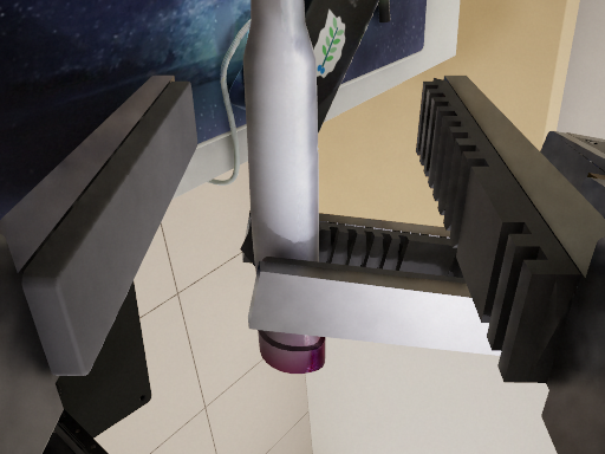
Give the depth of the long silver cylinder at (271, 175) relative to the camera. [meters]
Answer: Approximately 0.096 m
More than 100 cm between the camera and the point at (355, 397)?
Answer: Yes
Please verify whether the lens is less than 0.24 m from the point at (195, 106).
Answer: No
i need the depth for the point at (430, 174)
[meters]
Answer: Approximately 0.081 m
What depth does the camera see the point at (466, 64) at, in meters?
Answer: Approximately 1.056 m
